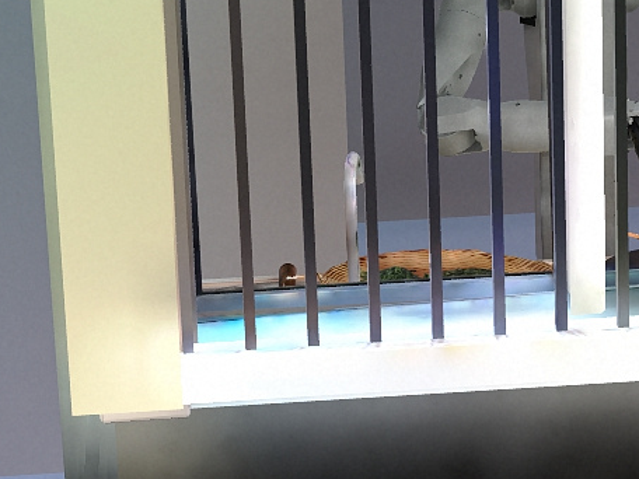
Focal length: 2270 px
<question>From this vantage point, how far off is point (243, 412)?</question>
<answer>Estimated at 13.1 feet.</answer>
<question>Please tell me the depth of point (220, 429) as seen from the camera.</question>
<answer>The depth is 13.2 feet.</answer>
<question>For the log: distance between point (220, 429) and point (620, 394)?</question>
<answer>Just about 2.3 feet.</answer>
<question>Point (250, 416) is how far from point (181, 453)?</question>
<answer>It comes to 0.5 feet.</answer>
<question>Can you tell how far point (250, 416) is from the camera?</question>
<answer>About 13.2 feet.</answer>
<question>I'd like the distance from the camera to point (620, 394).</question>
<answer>That's 13.3 feet.</answer>
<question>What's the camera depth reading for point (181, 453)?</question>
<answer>Approximately 13.2 feet.</answer>
